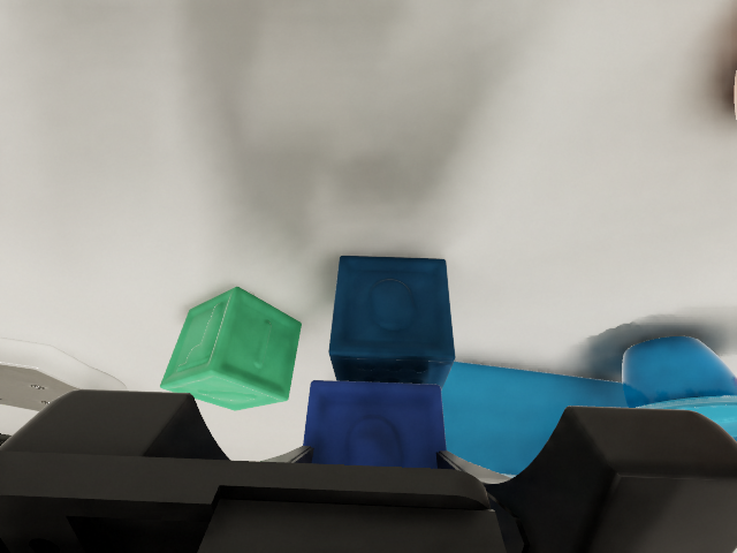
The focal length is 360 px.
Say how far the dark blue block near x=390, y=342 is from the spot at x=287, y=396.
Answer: 9.4cm.
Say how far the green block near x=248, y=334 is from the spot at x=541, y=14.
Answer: 19.2cm.
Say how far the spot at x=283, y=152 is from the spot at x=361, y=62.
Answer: 4.4cm.
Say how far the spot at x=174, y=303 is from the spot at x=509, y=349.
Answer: 23.4cm.
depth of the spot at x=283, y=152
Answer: 13.5cm.
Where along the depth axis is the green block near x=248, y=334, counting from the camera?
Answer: 20.8cm.
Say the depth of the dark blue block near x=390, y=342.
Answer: 15.6cm.
